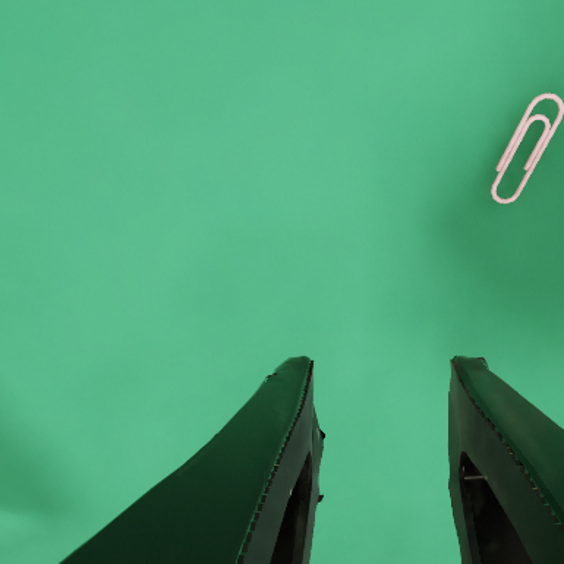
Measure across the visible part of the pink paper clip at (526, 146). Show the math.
Real size: about 2.8 cm
Edge pixels: (496, 202), (555, 94)
Apparent size = sqrt((555 - 496)^2 + (202 - 94)^2) = 123 px
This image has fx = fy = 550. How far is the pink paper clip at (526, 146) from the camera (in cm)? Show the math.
Depth = focal length * real size / apparent size = 550 * 2.8 / 123 = 12.5 cm
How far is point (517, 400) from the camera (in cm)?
6.7
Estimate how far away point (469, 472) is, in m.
0.075
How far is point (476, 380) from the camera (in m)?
0.074
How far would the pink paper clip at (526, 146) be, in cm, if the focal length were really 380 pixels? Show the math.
Depth = focal length * real size / apparent size = 380 * 2.8 / 123 = 8.7 cm
